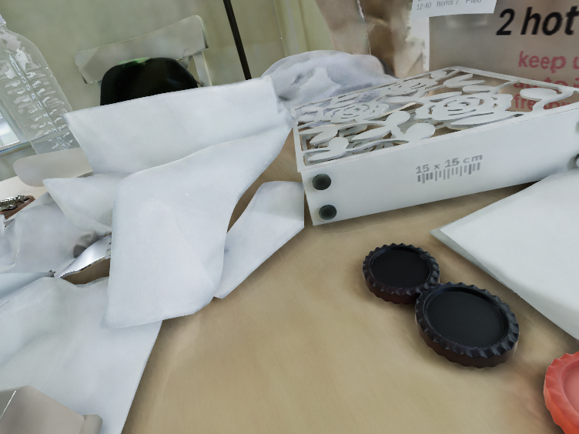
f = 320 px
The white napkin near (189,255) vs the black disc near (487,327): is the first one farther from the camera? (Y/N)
Y.
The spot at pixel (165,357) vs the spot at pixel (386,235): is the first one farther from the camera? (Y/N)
N.
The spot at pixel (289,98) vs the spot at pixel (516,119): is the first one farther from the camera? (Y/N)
Y.
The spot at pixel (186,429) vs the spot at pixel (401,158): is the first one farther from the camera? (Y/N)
N.
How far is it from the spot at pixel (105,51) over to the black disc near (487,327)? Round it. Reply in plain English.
In the real scene, the spot at pixel (105,51) and the black disc near (487,327) are separated by 116 centimetres, point to point.
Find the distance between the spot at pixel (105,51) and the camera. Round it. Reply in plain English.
The spot at pixel (105,51) lies at roughly 90 centimetres from the camera.
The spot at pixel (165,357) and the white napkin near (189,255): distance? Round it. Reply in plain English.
Between the spot at pixel (165,357) and the white napkin near (189,255), the distance is 5 centimetres.
